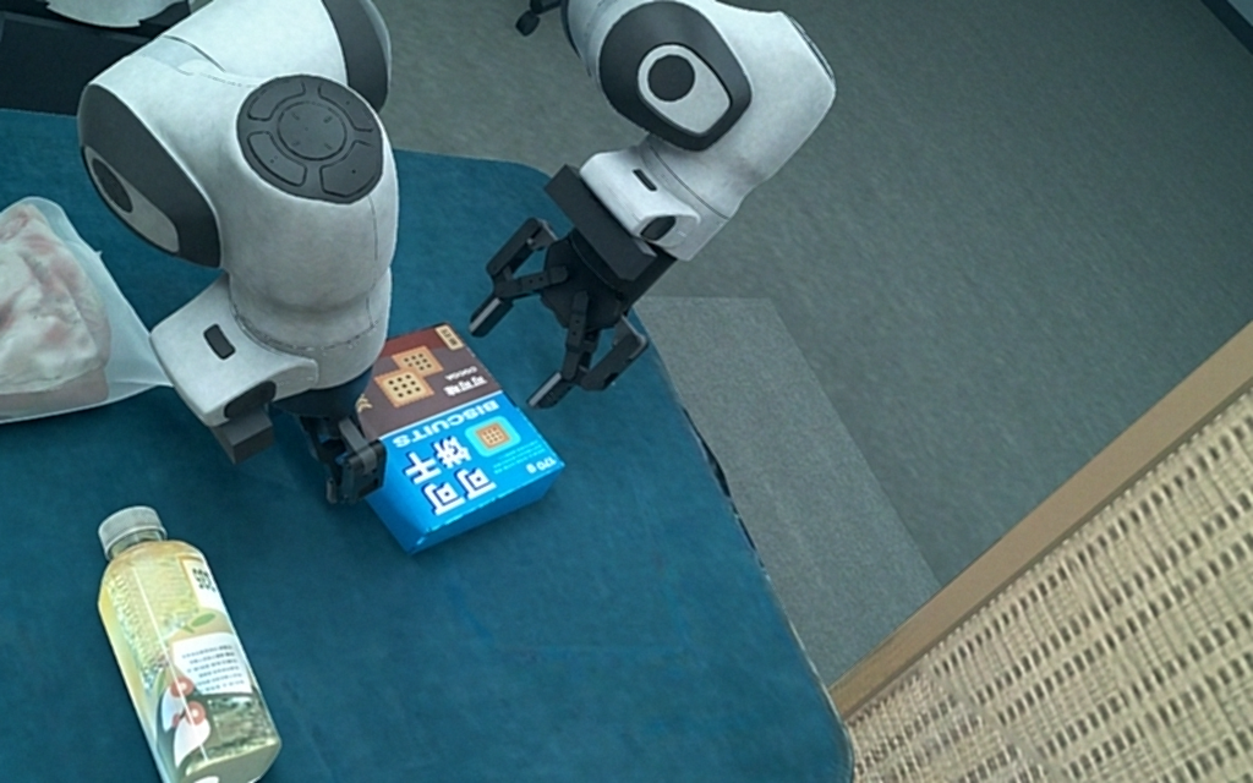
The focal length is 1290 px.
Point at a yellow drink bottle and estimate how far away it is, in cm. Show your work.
Location: (175, 683)
Edges: (126, 683), (238, 641)
Apparent span = √((238 - 126)² + (683 - 641)²) = 120 px
Physical span ≈ 6.8 cm
Depth = focal length × physical span / apparent span = 1290 × 6.8 / 120 = 73.1 cm
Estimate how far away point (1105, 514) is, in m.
0.95
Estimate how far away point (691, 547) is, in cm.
106.7
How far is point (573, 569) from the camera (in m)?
0.99
